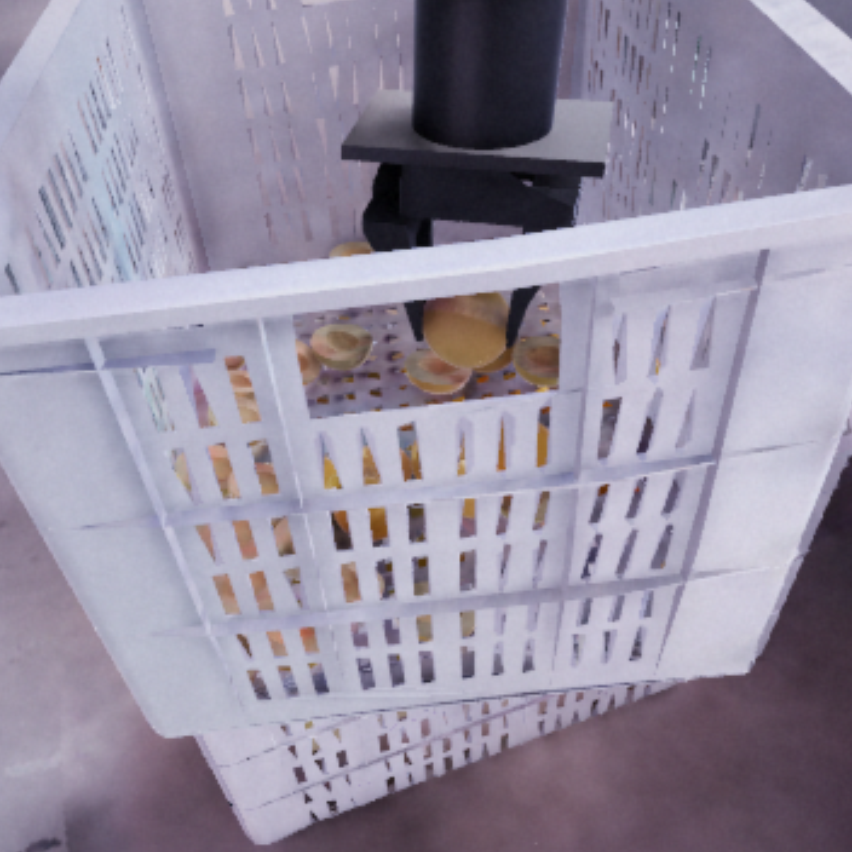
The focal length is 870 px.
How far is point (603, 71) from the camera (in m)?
0.604
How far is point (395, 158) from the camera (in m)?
0.341
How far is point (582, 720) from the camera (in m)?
0.761
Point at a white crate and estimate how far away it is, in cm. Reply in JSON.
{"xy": [749, 427], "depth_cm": 33.0}
